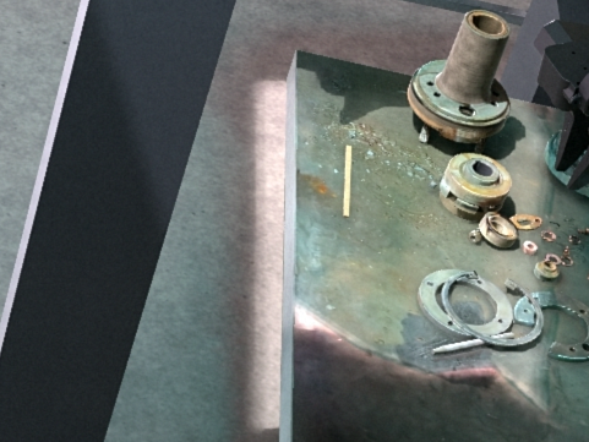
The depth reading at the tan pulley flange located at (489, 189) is 2.01 metres.
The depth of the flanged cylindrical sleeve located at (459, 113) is 2.06 metres.
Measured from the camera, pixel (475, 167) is 2.03 metres away.
